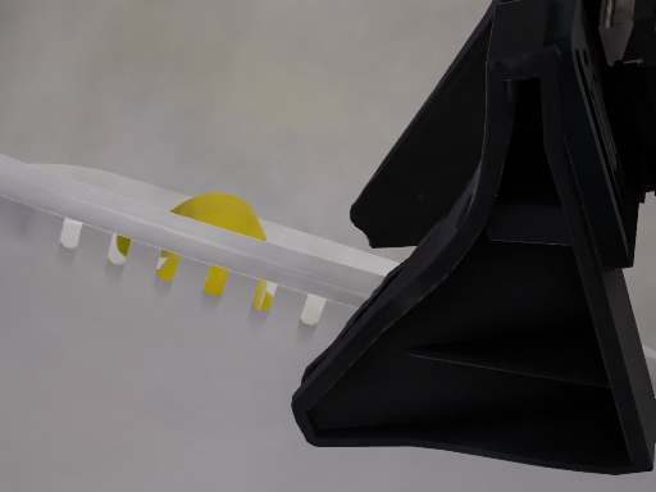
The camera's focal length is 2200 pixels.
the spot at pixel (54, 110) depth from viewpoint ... 77.1 cm
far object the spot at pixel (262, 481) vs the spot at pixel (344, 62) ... the spot at pixel (344, 62)
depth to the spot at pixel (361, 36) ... 76.3 cm
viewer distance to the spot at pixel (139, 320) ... 53.2 cm
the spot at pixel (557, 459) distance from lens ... 44.6 cm
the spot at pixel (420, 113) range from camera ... 51.4 cm
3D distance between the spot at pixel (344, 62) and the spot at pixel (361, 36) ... 1.1 cm
